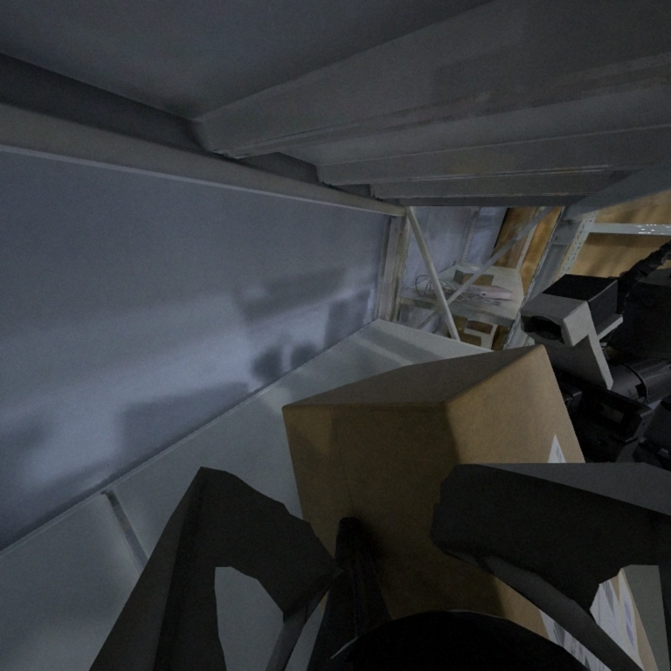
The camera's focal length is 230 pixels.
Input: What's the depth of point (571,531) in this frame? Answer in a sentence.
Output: Relative to the camera, point (571,531) sits at a depth of 0.6 inches.
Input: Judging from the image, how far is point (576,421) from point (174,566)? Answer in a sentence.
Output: The estimated distance from point (174,566) to point (576,421) is 10.5 inches.
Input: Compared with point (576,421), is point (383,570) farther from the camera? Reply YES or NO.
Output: NO
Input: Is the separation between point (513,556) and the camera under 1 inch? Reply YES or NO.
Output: YES
